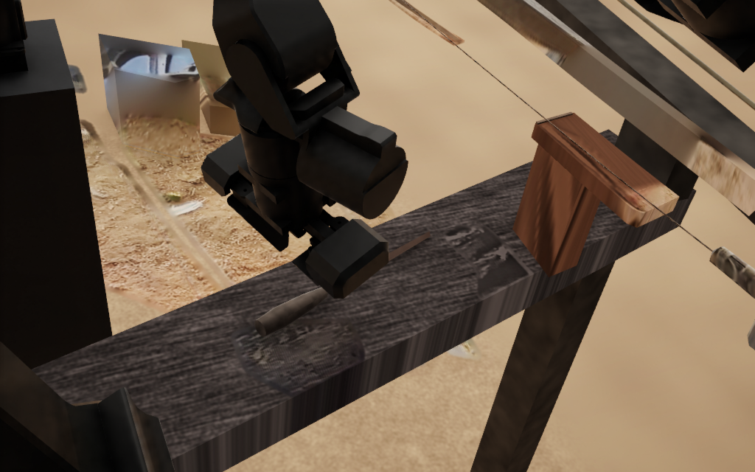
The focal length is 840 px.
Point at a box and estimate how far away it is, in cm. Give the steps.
Pixel: (145, 75)
Endpoints: (148, 42), (150, 150)
Size in the image = √((150 − 148)² + (150 − 42)²) = 108 px
Physical size ≈ 29.4 cm
Distance = focal length × physical size ÷ size in the image = 840 × 29.4 ÷ 108 = 228.7 cm
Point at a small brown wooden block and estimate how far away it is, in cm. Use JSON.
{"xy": [549, 225], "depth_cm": 89.9}
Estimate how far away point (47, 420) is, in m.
0.31
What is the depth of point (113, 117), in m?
2.40
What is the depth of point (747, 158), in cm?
89.7
